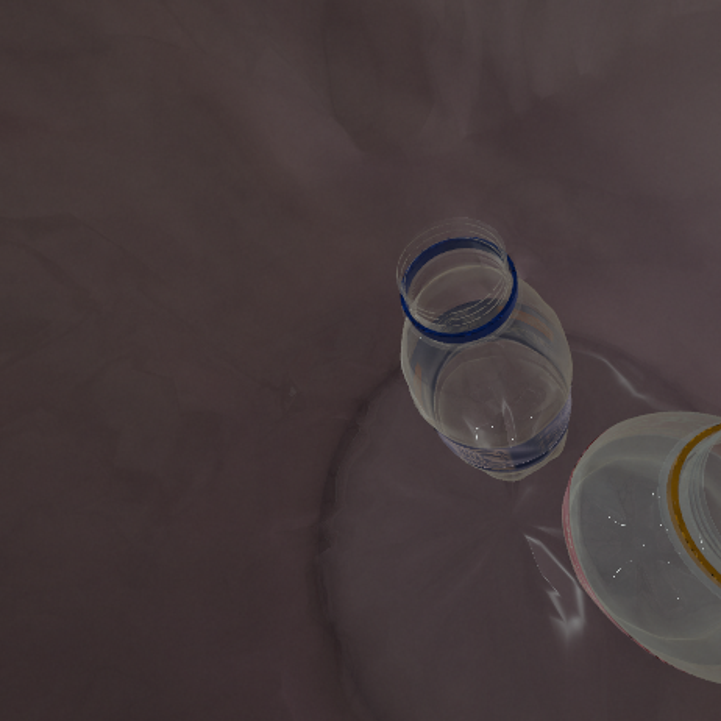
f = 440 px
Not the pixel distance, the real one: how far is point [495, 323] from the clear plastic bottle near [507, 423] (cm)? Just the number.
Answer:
4.1
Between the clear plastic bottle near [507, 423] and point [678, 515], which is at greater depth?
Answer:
clear plastic bottle near [507, 423]
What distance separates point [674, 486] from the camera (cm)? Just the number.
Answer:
7.3
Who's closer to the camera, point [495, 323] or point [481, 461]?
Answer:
point [495, 323]
